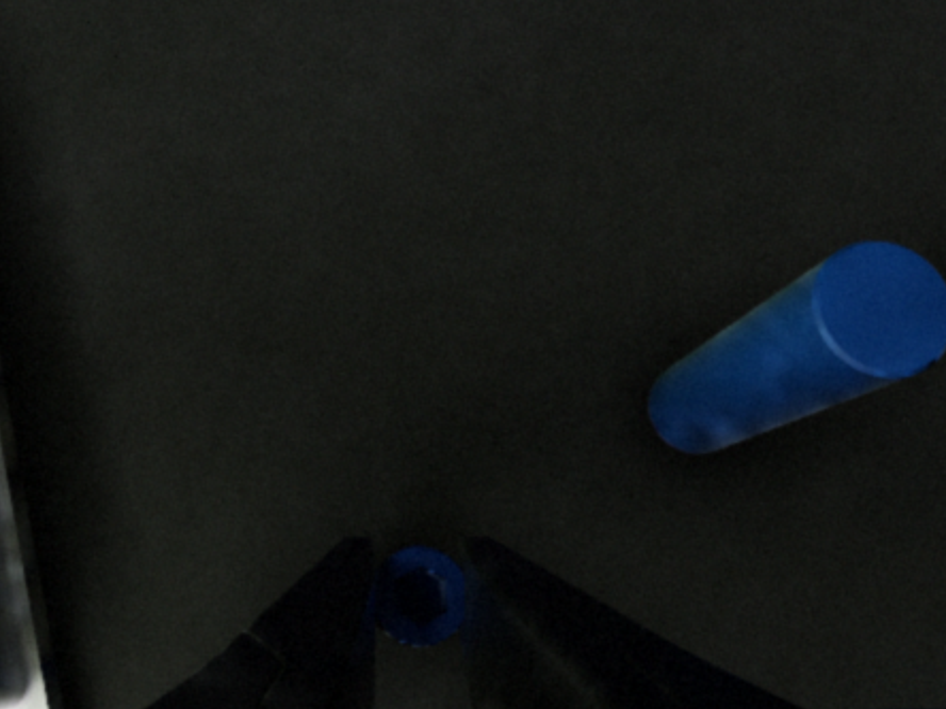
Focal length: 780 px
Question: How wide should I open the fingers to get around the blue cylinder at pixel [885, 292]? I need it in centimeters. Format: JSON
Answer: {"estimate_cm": 1.6}

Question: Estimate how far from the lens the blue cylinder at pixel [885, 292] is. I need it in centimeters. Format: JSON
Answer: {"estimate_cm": 8.7}

